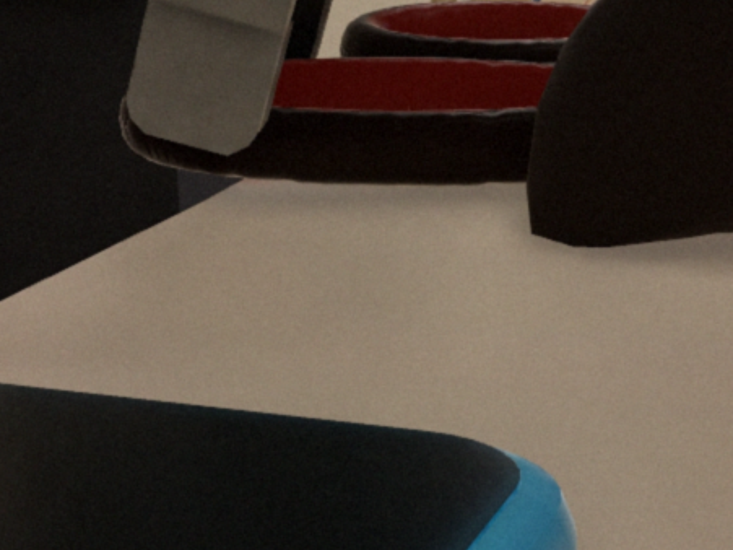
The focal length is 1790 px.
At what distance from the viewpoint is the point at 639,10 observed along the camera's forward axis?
23.6 cm

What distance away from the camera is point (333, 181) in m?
0.26

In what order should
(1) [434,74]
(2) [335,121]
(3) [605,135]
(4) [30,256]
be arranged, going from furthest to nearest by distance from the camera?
(4) [30,256] > (1) [434,74] > (2) [335,121] > (3) [605,135]

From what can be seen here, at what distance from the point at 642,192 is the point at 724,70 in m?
0.02

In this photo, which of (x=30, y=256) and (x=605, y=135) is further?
(x=30, y=256)

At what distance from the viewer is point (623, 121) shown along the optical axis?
22.6 centimetres

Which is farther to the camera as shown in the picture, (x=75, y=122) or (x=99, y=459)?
(x=75, y=122)

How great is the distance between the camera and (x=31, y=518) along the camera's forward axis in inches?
4.12

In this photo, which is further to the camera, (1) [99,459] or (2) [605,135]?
(2) [605,135]

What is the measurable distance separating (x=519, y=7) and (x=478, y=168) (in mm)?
84

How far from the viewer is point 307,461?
0.11 meters

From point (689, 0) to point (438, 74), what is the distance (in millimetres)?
63

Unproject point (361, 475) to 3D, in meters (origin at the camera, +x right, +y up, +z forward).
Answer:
(0.000, -0.012, 0.110)

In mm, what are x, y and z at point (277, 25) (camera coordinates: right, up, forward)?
(-11, 32, 230)

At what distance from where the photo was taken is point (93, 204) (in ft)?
2.27

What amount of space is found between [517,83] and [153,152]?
0.06 m

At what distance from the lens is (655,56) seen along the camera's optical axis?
9.03 inches

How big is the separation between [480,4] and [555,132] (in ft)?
0.34

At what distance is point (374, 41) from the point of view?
0.31 meters

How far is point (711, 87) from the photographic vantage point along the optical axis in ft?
0.73

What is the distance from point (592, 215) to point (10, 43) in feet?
1.63

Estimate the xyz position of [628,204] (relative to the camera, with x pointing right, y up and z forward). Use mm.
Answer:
(32, 9, 221)

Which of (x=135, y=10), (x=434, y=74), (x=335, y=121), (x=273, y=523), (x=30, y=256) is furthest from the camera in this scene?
(x=30, y=256)
